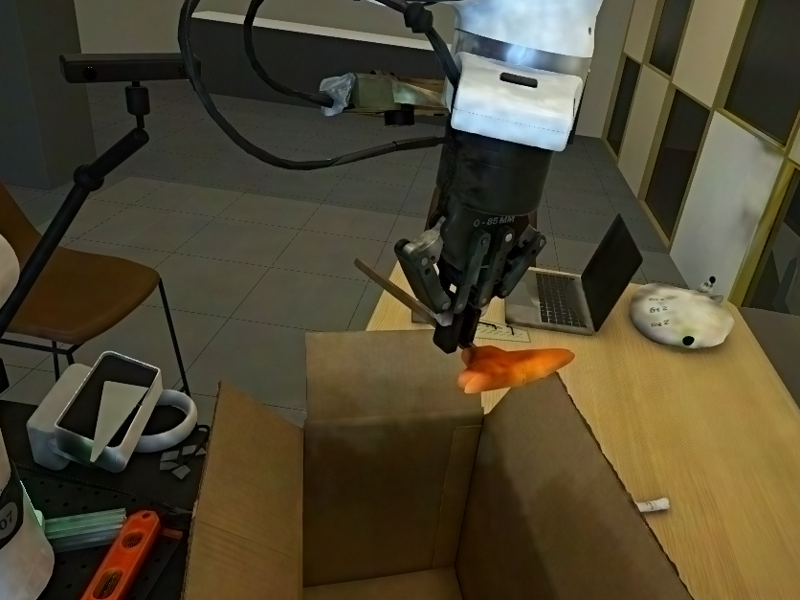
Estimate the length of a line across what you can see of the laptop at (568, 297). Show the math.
Actual size ≈ 30.5 cm
Edges: (522, 326), (640, 253)
Apparent size = √((640 - 522)² + (326 - 253)²) = 139 px
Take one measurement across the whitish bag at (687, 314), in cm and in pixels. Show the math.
Actual size ≈ 22.9 cm
Edges: (631, 320), (726, 310)
Apparent size = √((726 - 631)² + (320 - 310)²) = 96 px
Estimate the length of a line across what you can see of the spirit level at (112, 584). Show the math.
Actual size ≈ 4.2 cm
Edges: (94, 574), (127, 593)
Apparent size = √((127 - 94)² + (593 - 574)²) = 38 px
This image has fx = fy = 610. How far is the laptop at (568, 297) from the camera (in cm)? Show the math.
Distance = focal length · actual size / apparent size = 610 · 30.5 / 139 = 133.8 cm
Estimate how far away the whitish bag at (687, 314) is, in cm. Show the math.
Distance = focal length · actual size / apparent size = 610 · 22.9 / 96 = 145.5 cm
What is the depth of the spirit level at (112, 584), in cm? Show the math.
Distance = focal length · actual size / apparent size = 610 · 4.2 / 38 = 67.4 cm
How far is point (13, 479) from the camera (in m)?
0.605
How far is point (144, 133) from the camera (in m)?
0.885
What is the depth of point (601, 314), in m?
1.395
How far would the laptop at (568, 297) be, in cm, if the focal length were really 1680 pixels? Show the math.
Distance = focal length · actual size / apparent size = 1680 · 30.5 / 139 = 368.6 cm
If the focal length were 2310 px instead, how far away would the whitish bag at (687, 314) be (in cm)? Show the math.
Distance = focal length · actual size / apparent size = 2310 · 22.9 / 96 = 551.0 cm
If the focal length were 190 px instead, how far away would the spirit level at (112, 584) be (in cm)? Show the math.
Distance = focal length · actual size / apparent size = 190 · 4.2 / 38 = 21.0 cm
